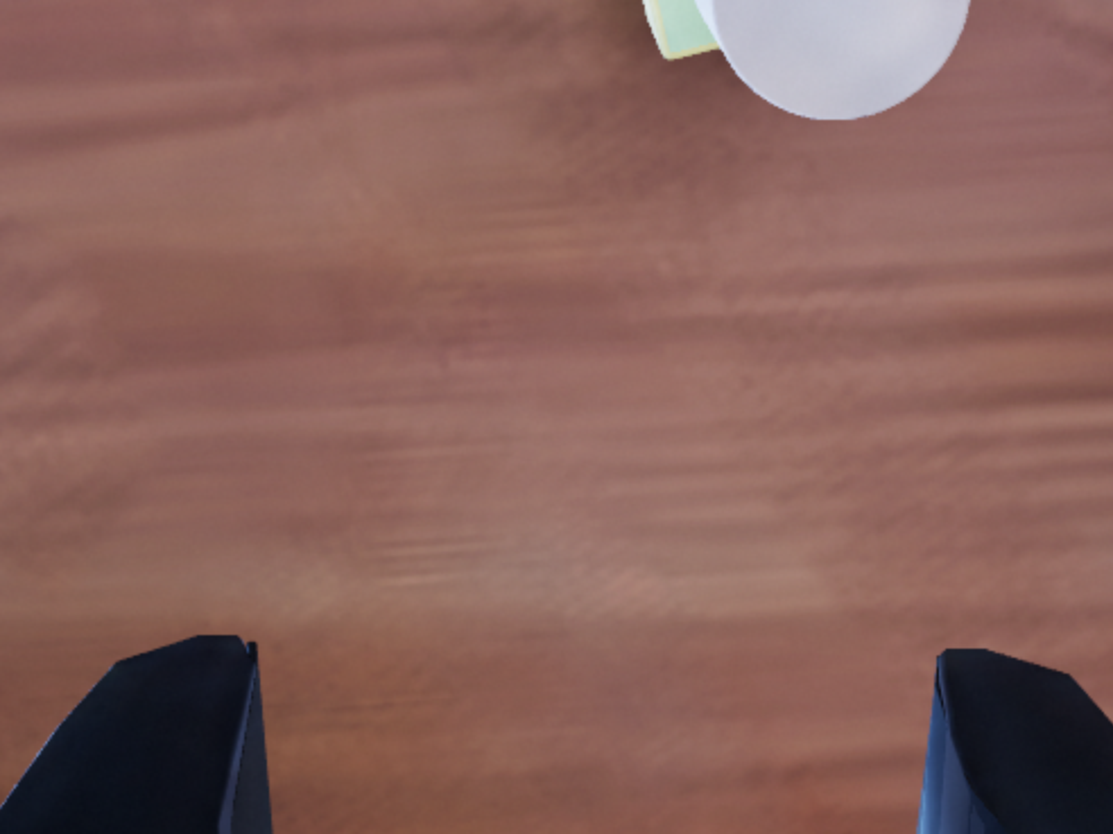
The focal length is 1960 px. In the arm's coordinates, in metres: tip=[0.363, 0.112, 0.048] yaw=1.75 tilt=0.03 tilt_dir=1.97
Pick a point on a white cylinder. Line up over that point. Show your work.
White cylinder: at (853, 32)
Where the gripper would land: (557, 299)
Offset right in the image ≈ 0.032 m
Offset up in the image ≈ 0.049 m
Image right, in the arm's axes = (cos(yaw), sin(yaw)) = (cos(1.75), sin(1.75)) = (-0.178, 0.984)
Image up, in the arm's axes = (-sin(yaw), cos(yaw)) = (-0.984, -0.178)
Move = offset right × image right + offset up × image up = 0.032 × (-0.178, 0.984) + 0.049 × (-0.984, -0.178) = (-0.054, 0.023) m
Target = tip + move = (0.363, 0.112) + (-0.054, 0.023) = (0.309, 0.135) m
Length of the move = √((-0.054)² + 0.023²) = 0.059 m
Lined up to begin with (within 0.02 m)? 0.059 ≥ 0.02, so no
